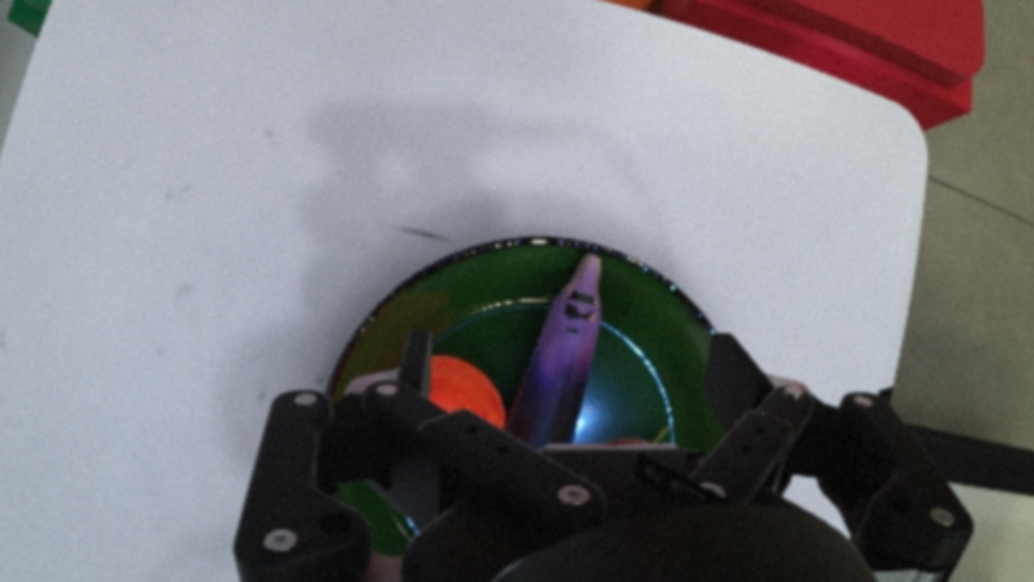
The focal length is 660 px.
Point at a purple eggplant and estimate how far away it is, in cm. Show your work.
Pixel: (570, 331)
Endpoints: (538, 343), (591, 361)
Size in the image = sqrt((591 - 538)**2 + (361 - 343)**2) = 56 px
True size ~ 2.8 cm
Depth = focal length * true size / size in the image = 660 * 2.8 / 56 = 33.0 cm
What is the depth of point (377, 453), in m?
0.150
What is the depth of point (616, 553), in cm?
7.1
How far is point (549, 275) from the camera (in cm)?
33.5
